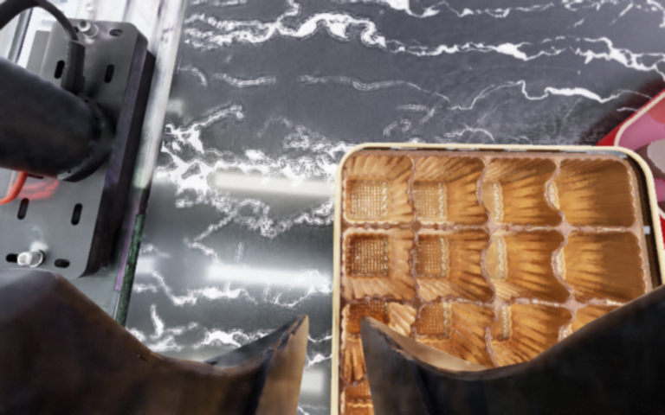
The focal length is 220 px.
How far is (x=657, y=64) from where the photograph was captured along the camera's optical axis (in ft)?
0.655

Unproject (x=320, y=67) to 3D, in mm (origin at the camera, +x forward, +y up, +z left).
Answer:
(198, 126, 10)

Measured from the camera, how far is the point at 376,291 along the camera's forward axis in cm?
13.6

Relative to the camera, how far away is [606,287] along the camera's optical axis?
141mm

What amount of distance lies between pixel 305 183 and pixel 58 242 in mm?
179

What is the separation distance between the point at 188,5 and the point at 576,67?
0.356 metres

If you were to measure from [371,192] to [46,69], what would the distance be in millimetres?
272

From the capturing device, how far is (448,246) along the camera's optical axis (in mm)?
166

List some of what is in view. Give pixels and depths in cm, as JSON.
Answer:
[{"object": "gold box", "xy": [656, 264], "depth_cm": 12.6}]

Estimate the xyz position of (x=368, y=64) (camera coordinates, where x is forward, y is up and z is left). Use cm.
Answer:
(19.9, 12.8, -3.2)

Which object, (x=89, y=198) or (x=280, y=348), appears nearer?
(x=280, y=348)

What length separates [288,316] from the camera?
17.4 centimetres

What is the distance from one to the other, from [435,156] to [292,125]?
0.120 m

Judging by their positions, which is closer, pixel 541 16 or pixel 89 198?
pixel 89 198

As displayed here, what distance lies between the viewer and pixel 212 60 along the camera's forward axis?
7.82 inches

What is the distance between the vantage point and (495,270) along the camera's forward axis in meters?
0.168

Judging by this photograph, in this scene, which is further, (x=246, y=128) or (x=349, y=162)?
(x=246, y=128)

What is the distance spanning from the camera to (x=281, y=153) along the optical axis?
0.189m
